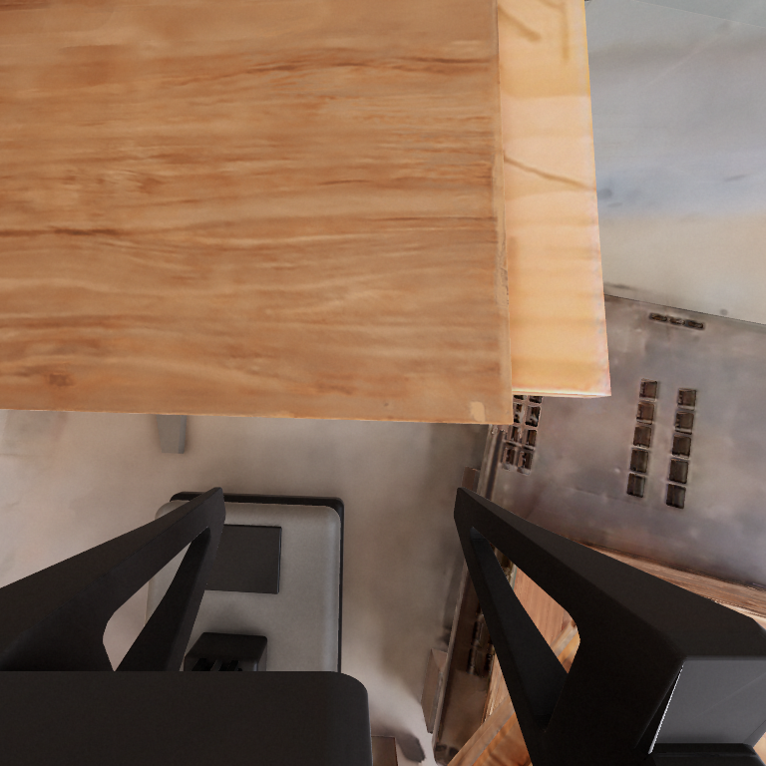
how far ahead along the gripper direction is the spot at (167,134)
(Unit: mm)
147 millimetres forward.

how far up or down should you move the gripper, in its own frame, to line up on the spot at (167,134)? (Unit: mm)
It's 164 millimetres up.

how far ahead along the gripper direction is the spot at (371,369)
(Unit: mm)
69 millimetres forward.

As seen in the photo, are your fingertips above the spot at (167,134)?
No.

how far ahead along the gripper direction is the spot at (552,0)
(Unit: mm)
192 millimetres forward.

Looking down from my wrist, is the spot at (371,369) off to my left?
No

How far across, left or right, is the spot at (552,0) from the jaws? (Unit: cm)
14 centimetres to the right, approximately.

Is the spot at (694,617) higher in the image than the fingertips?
No.

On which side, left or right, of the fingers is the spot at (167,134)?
Looks like left.

